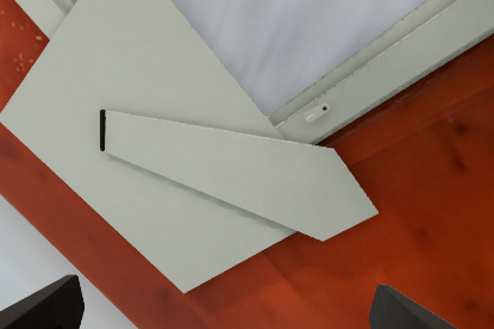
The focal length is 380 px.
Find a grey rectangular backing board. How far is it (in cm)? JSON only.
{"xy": [156, 177], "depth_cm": 34.5}
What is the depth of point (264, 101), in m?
0.30
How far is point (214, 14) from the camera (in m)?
0.28
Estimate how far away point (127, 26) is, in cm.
27.9
